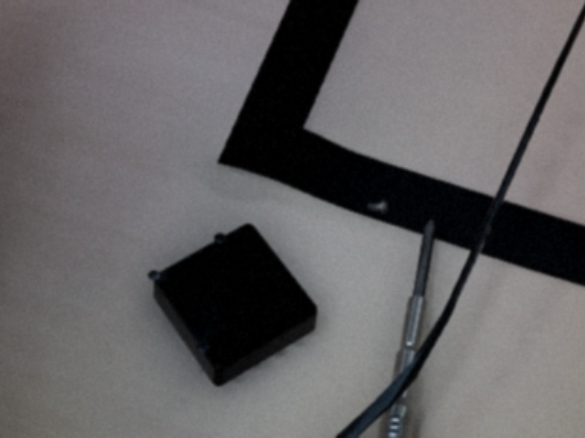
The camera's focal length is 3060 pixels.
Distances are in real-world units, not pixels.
What's the as-the-crow-flies distance from the spot at (334, 271) to the spot at (249, 31)? A rough figure will do. Reply in plain English. Answer: Straight-line distance, the spot at (334, 271) to the spot at (249, 31): 8 centimetres.
What distance separates the spot at (261, 218) from the spot at (241, 187)? A rough figure will do. Answer in a sentence. Answer: A string stretched from the spot at (261, 218) to the spot at (241, 187) would measure 1 centimetre.
Report the depth value at the spot at (303, 40). A rough figure will do. Answer in a sentence. Answer: The spot at (303, 40) appears at a camera distance of 79 centimetres.
How far into the scene is the spot at (261, 218), counting from the camera? A rough figure will do. Answer in a sentence. Answer: The spot at (261, 218) has a depth from the camera of 76 centimetres.
Find the depth of the spot at (238, 423). A rough figure will do. Answer in a sentence. Answer: The camera sees the spot at (238, 423) at a depth of 72 centimetres.
What's the distance to the spot at (334, 271) from the camera position? A rough figure will do. Answer in a sentence. Answer: Seen from the camera, the spot at (334, 271) lies at a depth of 75 centimetres.
Find the depth of the spot at (241, 187). A rough figure will do. Answer in a sentence. Answer: From the viewpoint of this photo, the spot at (241, 187) is 76 centimetres away.
What's the 3D distance the spot at (302, 133) to the spot at (303, 40)? A rough figure will do. Answer in a sentence. Answer: The direct distance between the spot at (302, 133) and the spot at (303, 40) works out to 3 centimetres.
